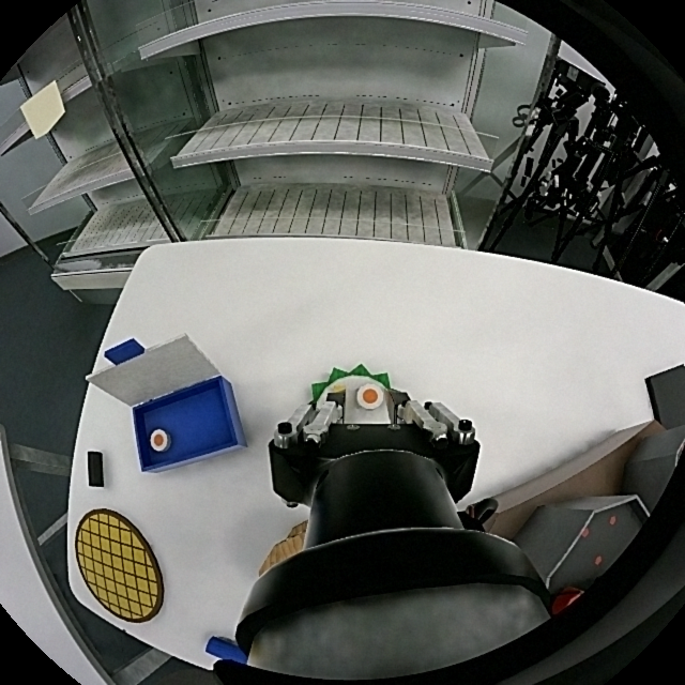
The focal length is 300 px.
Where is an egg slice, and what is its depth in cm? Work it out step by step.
Location: (373, 392)
Opposite edges: (369, 384), (369, 410)
Apparent size = 410 - 384 = 26 px
Real size ≈ 2.4 cm
Depth = focal length * real size / apparent size = 300 * 2.4 / 26 = 27.7 cm
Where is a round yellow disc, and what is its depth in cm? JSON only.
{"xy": [116, 543], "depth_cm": 22.9}
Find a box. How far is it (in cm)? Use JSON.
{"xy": [206, 436], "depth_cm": 28.4}
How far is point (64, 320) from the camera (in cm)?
123.6
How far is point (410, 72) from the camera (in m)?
0.650
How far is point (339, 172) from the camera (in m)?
1.060
